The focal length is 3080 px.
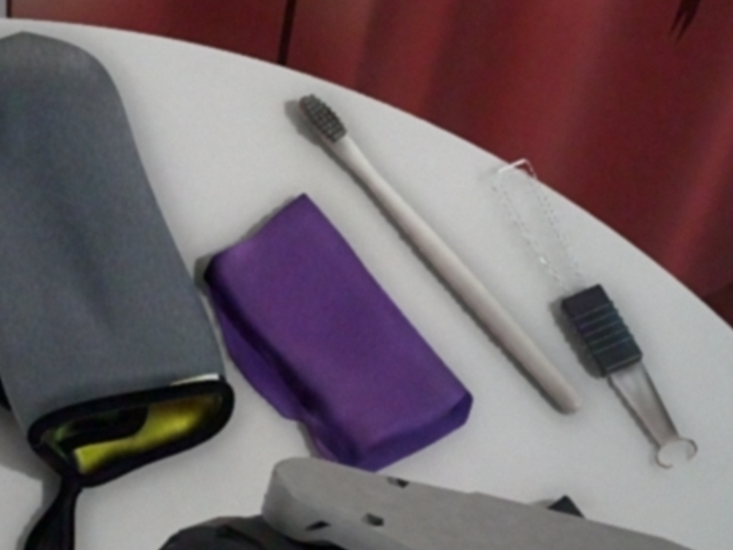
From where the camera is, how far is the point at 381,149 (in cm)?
123.4

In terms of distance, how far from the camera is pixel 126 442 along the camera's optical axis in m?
1.159

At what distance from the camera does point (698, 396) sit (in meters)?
1.200

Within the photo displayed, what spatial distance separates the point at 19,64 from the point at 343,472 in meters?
0.348

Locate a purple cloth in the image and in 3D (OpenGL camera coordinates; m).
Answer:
(316, 318), at (-0.019, -0.017, -1.183)

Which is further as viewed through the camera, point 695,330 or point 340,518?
point 695,330

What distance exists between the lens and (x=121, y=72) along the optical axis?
123.7 centimetres

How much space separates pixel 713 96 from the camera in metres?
1.827

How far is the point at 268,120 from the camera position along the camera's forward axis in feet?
4.050

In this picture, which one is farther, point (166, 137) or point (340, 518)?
point (166, 137)

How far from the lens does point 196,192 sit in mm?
1216

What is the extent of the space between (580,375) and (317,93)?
0.158 m

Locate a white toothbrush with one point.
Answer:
(540, 367)

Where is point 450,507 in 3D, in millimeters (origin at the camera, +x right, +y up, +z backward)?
(25, -69, -914)

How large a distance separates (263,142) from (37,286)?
0.124 m

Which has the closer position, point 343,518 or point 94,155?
point 343,518

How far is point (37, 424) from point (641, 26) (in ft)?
2.549

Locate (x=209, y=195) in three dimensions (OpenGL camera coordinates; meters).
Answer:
(-0.062, 0.031, -1.216)

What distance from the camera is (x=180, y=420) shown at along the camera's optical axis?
116.5 centimetres
